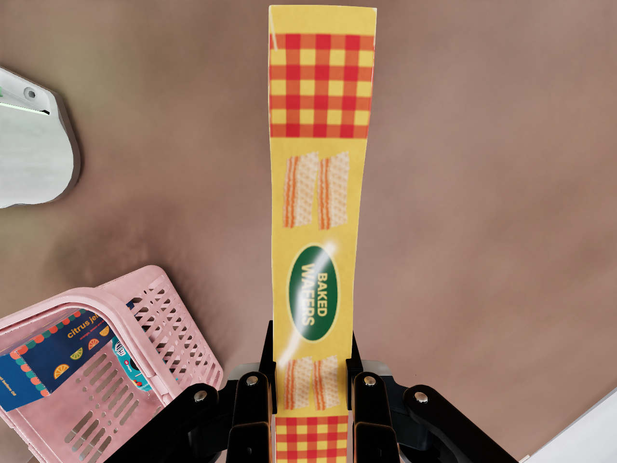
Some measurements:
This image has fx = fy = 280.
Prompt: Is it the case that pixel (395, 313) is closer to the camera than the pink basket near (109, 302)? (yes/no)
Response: no

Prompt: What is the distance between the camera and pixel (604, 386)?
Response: approx. 49.8 cm

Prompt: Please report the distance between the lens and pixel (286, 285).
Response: approx. 11.1 cm

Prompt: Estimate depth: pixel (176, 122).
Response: approx. 38.8 cm

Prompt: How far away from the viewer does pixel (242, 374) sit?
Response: approx. 11.6 cm

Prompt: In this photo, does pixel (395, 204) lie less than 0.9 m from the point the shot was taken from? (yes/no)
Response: yes

